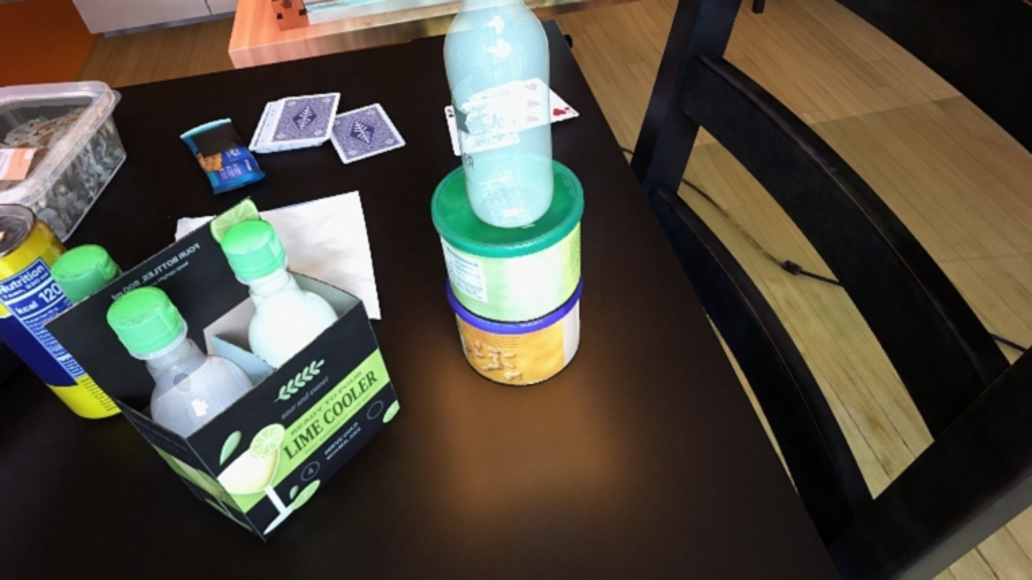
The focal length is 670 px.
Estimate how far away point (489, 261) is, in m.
0.364
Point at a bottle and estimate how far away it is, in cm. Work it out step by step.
Position in the image: (504, 117)
Edges: (454, 115), (549, 112)
Size in pixels = sqrt((549 - 454)**2 + (115 - 112)**2) = 95 px
Real size ~ 4.6 cm
Depth = focal length * real size / size in pixels = 670 * 4.6 / 95 = 32.4 cm
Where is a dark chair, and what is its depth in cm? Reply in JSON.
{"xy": [879, 273], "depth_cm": 37.7}
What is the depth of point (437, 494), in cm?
39.8
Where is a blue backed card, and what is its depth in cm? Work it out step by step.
Position in the image: (374, 138)
Edges: (332, 142), (392, 123)
Size in pixels = sqrt((392 - 332)**2 + (142 - 123)**2) = 63 px
Real size ~ 6.3 cm
Depth = focal length * real size / size in pixels = 670 * 6.3 / 63 = 67.0 cm
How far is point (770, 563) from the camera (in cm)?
35.6
